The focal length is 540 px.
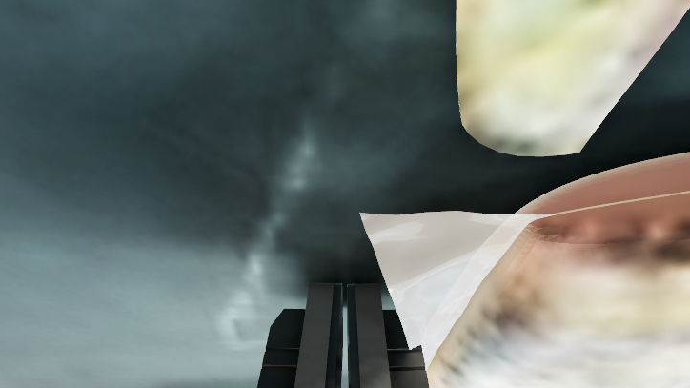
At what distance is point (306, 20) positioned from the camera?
6.5 cm

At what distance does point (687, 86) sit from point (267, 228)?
7.0 cm

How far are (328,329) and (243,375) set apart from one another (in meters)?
0.075

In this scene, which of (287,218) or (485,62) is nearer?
(485,62)

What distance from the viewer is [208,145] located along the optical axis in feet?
0.270

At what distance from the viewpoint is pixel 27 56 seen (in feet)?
0.226

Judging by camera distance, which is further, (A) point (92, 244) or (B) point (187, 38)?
(A) point (92, 244)

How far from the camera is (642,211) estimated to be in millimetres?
72

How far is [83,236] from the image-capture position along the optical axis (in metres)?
0.102

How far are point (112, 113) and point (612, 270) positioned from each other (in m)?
0.072

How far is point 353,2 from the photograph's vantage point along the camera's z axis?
0.063m

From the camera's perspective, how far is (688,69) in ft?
0.232

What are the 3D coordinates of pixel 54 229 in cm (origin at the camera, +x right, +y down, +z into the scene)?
(-5.3, 0.6, 10.0)

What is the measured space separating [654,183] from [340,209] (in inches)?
1.91

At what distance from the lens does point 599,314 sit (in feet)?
0.254

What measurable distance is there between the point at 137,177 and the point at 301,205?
0.089 feet

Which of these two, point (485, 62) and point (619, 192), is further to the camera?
point (619, 192)

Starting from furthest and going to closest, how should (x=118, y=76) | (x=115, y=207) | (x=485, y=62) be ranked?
(x=115, y=207)
(x=118, y=76)
(x=485, y=62)

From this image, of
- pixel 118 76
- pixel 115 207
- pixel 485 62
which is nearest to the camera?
pixel 485 62

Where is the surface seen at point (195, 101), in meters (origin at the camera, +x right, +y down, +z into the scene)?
(-0.021, -0.013, 0.075)

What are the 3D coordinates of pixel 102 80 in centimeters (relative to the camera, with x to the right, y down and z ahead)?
(-3.2, -1.5, 7.2)

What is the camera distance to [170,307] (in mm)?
126

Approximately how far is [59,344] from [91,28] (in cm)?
10.8
